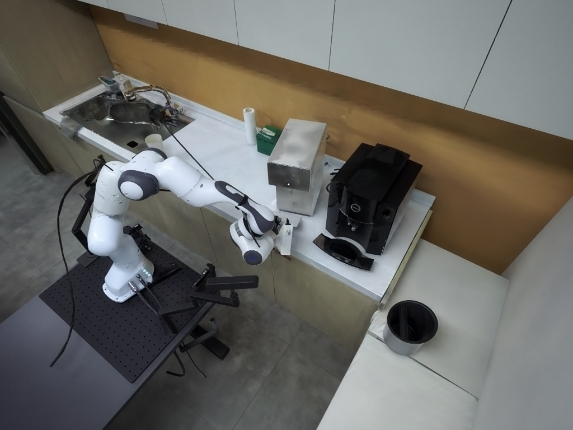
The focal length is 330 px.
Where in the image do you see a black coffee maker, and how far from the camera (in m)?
(385, 196), 1.254 m

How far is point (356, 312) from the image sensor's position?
5.086 feet

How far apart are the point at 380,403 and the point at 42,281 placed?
2.40 metres

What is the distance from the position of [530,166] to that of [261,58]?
129.9 cm

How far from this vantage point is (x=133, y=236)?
1.68 metres

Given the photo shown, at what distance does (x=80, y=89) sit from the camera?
2.41m

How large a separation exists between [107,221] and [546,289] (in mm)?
1531

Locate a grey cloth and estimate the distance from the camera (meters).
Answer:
(69, 126), 2.120 meters

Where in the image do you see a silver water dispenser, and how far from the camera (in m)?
(295, 172), 1.289 m

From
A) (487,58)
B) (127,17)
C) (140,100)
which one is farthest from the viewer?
(140,100)

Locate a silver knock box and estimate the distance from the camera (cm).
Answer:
[390,341], 127.2 cm

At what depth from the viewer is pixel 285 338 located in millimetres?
2074

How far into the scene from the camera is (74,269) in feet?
5.11

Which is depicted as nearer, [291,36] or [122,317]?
[291,36]

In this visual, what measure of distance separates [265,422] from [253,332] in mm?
498

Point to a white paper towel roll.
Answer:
(250,121)

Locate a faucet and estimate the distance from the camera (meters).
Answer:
(172, 108), 2.172 meters

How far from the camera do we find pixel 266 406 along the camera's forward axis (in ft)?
6.00

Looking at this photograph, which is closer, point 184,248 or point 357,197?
point 357,197

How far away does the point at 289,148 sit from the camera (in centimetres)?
134.4

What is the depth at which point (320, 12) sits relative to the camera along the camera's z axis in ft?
3.43

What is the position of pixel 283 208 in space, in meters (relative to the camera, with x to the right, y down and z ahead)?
(-0.015, -0.034, 1.605)

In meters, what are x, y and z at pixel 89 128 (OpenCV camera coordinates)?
(-1.462, -0.643, 2.455)
